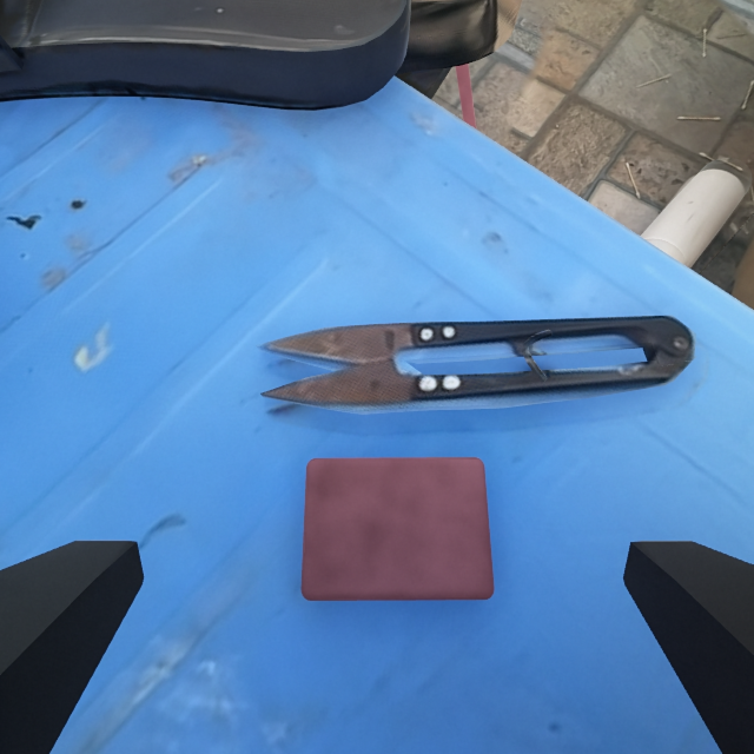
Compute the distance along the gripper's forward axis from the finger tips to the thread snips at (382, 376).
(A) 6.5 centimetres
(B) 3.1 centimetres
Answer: (A)
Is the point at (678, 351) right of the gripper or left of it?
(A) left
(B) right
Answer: (B)
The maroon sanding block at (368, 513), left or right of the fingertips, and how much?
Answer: Left: 0.3 centimetres
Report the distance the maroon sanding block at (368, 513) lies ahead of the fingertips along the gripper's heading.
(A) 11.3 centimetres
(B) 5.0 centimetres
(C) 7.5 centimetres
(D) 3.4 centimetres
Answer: (D)
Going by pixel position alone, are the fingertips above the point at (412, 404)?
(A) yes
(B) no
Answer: (B)
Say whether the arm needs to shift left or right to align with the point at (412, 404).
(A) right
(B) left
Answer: (A)
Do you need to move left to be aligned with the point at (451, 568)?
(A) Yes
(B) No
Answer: (B)
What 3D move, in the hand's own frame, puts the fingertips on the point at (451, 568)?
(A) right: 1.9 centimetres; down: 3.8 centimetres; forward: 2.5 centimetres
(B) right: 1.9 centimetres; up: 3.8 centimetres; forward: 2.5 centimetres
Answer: (A)
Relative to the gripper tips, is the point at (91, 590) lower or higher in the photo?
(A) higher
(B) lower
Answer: (B)
